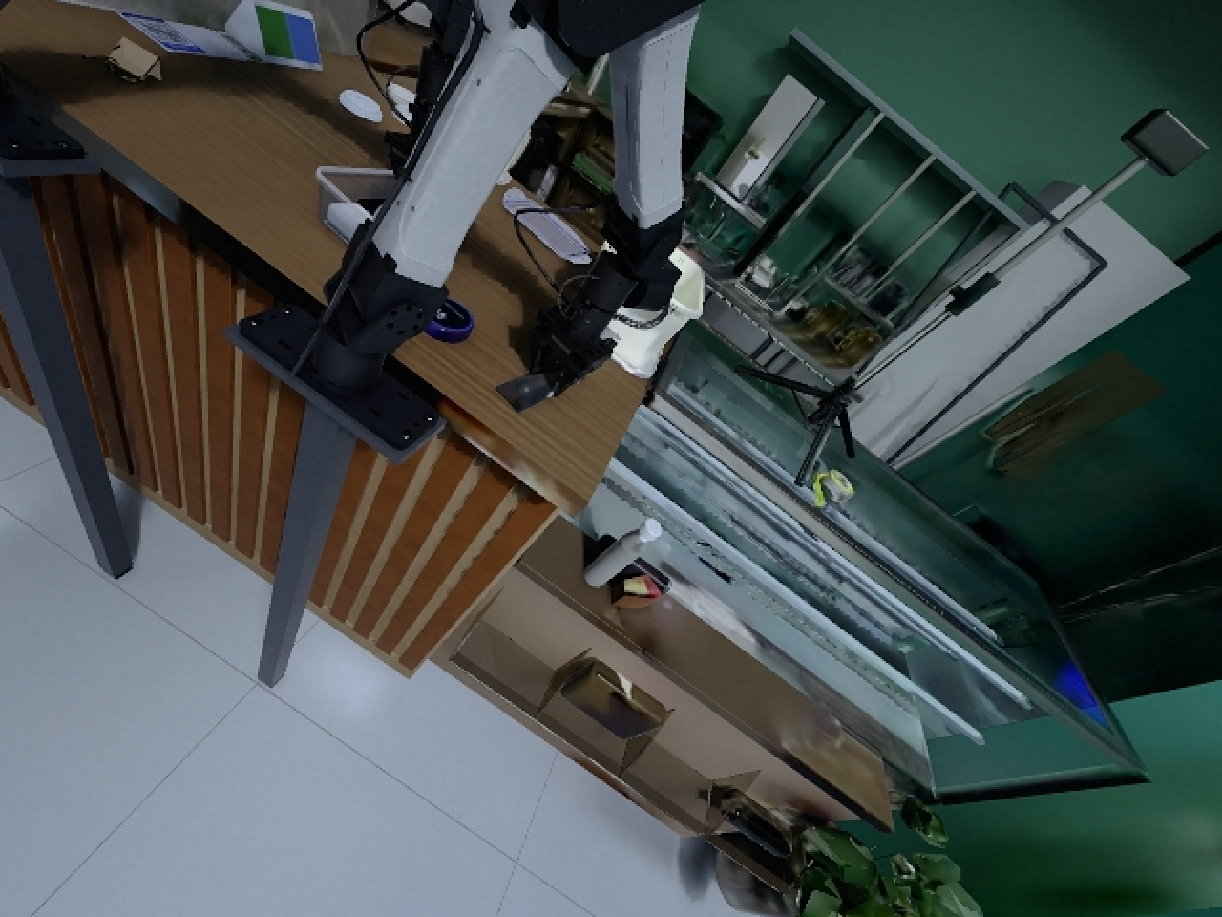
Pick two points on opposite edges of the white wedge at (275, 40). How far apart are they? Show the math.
Real size ≈ 10.9 cm
Opposite edges: (269, 62), (285, 6)
Size in pixels = √((285 − 269)² + (62 − 6)²) = 58 px
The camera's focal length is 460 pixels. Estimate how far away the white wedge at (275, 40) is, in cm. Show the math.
Depth = focal length × real size / size in pixels = 460 × 10.9 / 58 = 86.4 cm
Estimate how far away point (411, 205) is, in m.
0.354
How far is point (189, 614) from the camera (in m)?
1.152
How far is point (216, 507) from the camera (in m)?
1.121
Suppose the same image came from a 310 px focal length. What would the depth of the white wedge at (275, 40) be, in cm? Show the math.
Depth = focal length × real size / size in pixels = 310 × 10.9 / 58 = 58.3 cm
